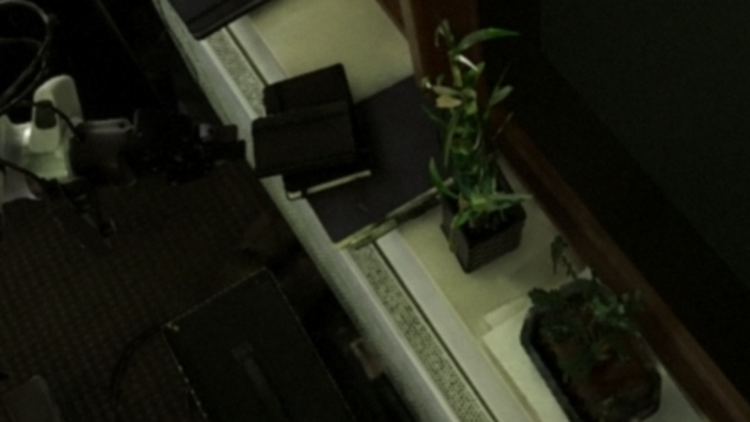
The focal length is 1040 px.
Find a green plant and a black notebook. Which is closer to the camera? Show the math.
Green plant: at (604, 393), depth ≈ 92.3 cm
Black notebook: at (309, 147), depth ≈ 109.0 cm
Comparison: 92.3 < 109.0
Closer to the camera: green plant
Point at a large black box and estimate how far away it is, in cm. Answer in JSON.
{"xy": [225, 340], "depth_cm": 173.3}
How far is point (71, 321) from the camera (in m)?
2.26
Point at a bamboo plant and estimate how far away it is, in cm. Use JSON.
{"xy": [484, 188], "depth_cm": 96.3}
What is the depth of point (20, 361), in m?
2.23
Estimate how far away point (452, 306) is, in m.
1.03
